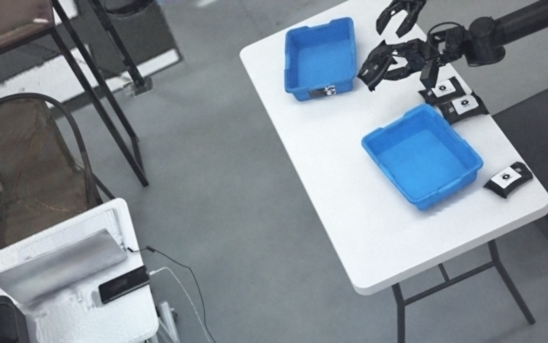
How far away does the blue bin located at (306, 56) sit from the point where this was shot?
Answer: 3.11 m
For the surface at (407, 283) and the laptop located at (37, 259), whose distance to the camera is larger?
Answer: the surface at (407, 283)
Would you say the surface at (535, 130) is behind the surface at (505, 198), depth-wise, from the camera's view? Write 1 for yes and 0 for no.
Answer: 1
How far is the surface at (7, 128) from where the picture was taken?
Answer: 3.53 m
In this picture, how far from the camera is the surface at (192, 330)?
Answer: 3.44 m
